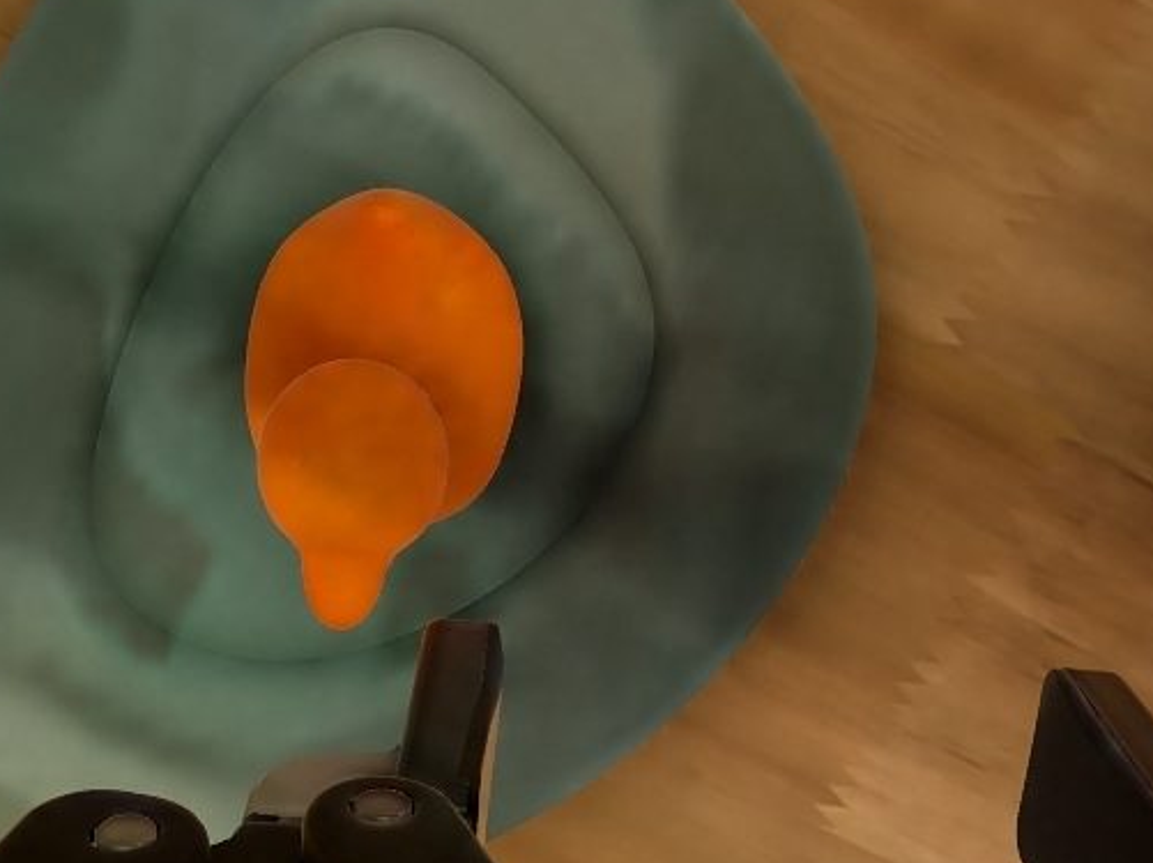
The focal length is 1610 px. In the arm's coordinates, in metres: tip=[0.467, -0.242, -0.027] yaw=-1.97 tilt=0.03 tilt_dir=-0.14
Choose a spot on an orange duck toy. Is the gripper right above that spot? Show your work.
Orange duck toy: at (348, 307)
Spot straight below the gripper: (707, 542)
Offset right in the picture ≈ -0.050 m
Offset up in the picture ≈ 0.031 m
Picture right, in the arm's axes = (cos(yaw), sin(yaw)) = (cos(-1.97), sin(-1.97)) = (-0.389, -0.921)
Picture up, in the arm's axes = (-sin(yaw), cos(yaw)) = (0.921, -0.389)
Move = offset right · picture right + offset up · picture up = -0.050 · (-0.389, -0.921) + 0.031 · (0.921, -0.389) = (0.048, 0.034) m
New position = tip + move = (0.467, -0.242) + (0.048, 0.034) = (0.515, -0.208) m
Length of the move = √(0.048² + 0.034²) = 0.059 m
Lined up (within 0.02 m)? 0.059 ≥ 0.02, so no
